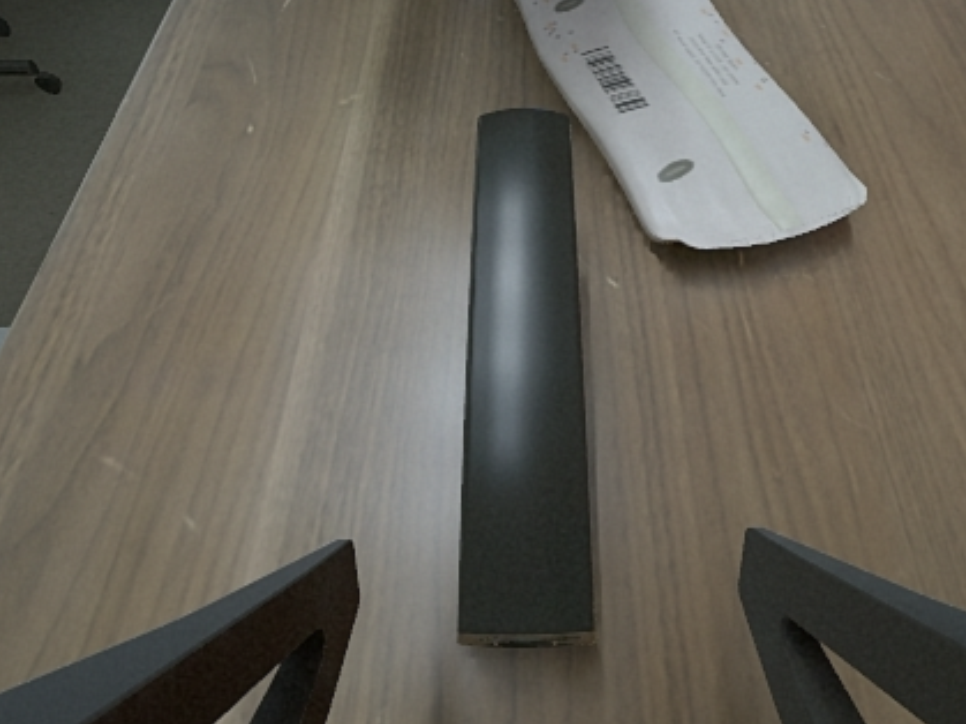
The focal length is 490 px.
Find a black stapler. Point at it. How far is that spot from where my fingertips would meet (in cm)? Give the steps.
Where the fingertips would meet: pixel (547, 565), depth ≈ 9.0 cm
Black stapler: pixel (531, 552), depth ≈ 11.3 cm
Ahead = object depth - fingertip depth = 11.3 - 9.0 = 2.3 cm
Right of the fingertips ≈ -0.3 cm
Down from the fingertips ≈ 0.7 cm
Straight-line distance = √(ahead² + right² + down²) = √(2.3² + (-0.3)² + 0.7²) = 2.4 cm
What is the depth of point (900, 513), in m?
0.16
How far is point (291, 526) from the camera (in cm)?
15.5
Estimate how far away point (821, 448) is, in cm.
16.6
